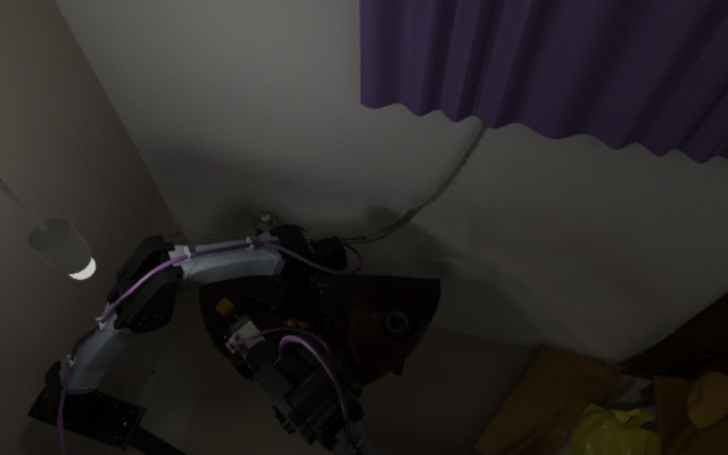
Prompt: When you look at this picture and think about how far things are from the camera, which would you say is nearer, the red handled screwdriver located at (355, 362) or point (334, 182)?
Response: the red handled screwdriver located at (355, 362)

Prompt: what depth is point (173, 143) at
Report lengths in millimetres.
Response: 1182 millimetres

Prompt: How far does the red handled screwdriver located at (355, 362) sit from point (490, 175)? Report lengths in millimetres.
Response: 477 millimetres

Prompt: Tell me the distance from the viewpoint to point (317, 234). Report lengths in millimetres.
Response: 1368 millimetres

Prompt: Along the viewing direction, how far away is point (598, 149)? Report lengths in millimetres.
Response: 887 millimetres

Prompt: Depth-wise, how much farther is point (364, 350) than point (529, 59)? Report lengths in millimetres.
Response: 281 millimetres

